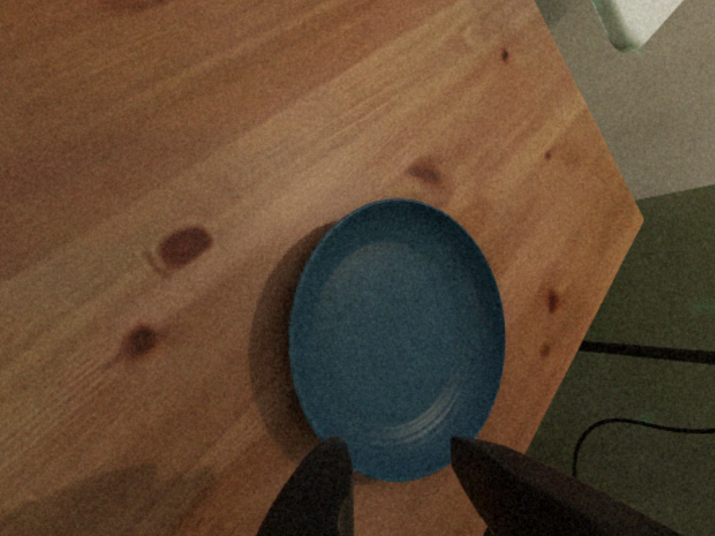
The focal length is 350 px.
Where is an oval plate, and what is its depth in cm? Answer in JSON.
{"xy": [375, 311], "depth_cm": 26.2}
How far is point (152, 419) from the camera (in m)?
0.195
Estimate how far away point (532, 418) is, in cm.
33.5
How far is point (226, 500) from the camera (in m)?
0.207
